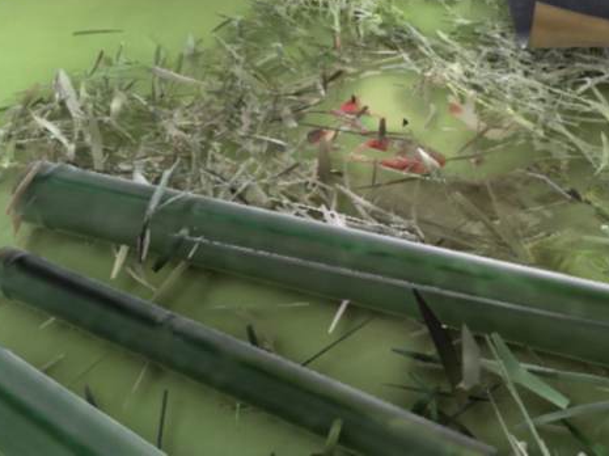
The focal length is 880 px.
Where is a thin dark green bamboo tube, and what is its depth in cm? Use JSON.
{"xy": [36, 283], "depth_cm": 38.6}
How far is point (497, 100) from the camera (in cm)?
50.2
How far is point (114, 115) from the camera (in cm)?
48.3
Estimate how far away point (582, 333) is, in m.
0.346
